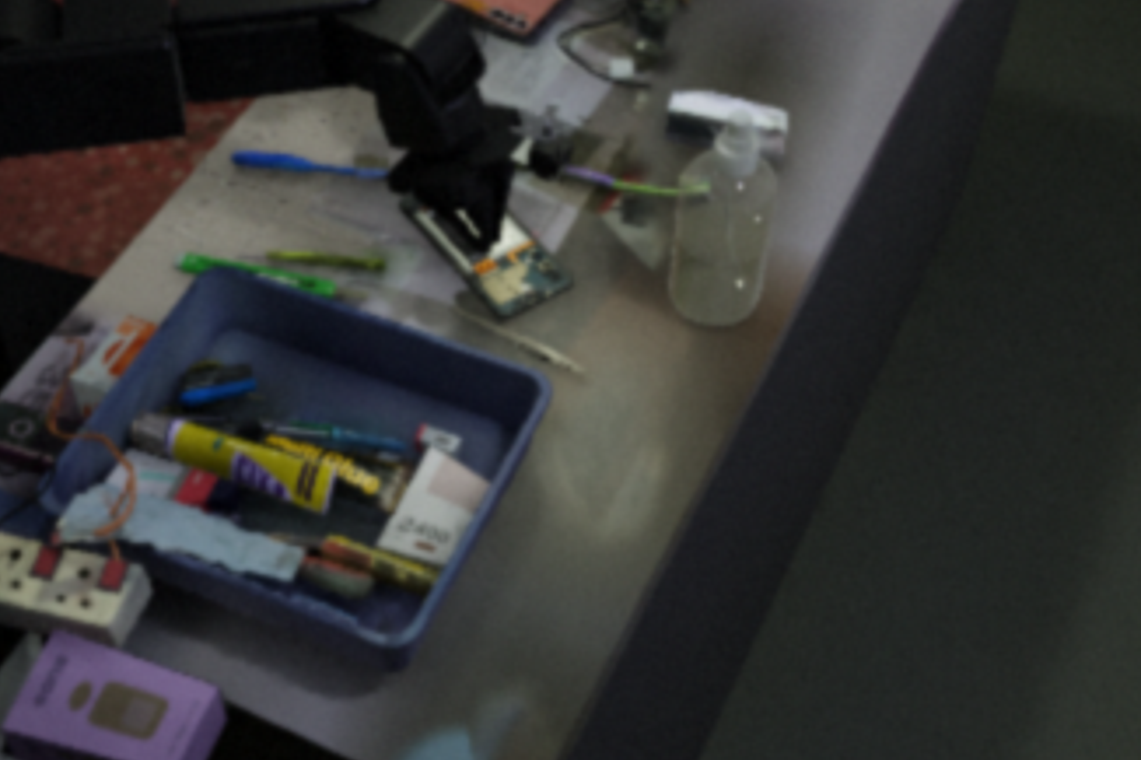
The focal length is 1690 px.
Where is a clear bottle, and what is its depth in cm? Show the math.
Location: (708, 208)
Opposite edges: (676, 234), (769, 245)
Apparent size = sqrt((769 - 676)^2 + (245 - 234)^2) = 94 px
Actual size ≈ 7.0 cm
Depth = focal length * actual size / apparent size = 1690 * 7.0 / 94 = 125.9 cm
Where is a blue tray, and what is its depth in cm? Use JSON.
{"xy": [390, 383], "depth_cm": 130.4}
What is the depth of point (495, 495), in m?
1.163
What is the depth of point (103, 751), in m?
1.071
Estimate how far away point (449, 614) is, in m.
1.178
